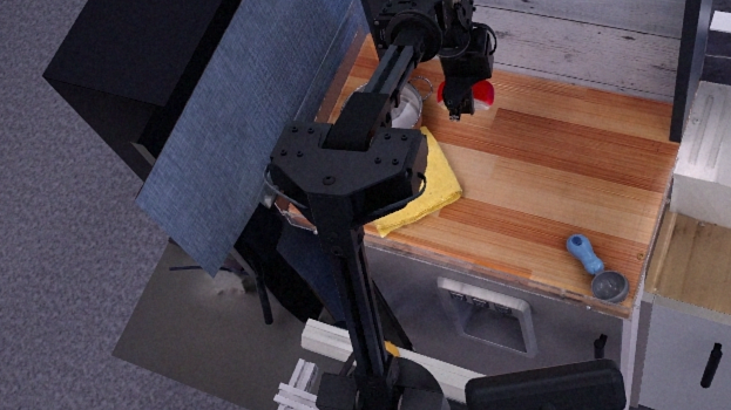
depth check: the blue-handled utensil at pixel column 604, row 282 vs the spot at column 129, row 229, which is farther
the spot at column 129, row 229
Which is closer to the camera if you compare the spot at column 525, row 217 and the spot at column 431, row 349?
the spot at column 525, row 217
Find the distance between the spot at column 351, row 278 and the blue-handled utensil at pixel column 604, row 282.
37.2 centimetres
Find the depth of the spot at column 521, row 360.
128.0 centimetres
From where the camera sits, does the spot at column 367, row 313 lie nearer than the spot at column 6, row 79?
yes
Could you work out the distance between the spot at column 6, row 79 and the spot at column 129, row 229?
58.2 centimetres
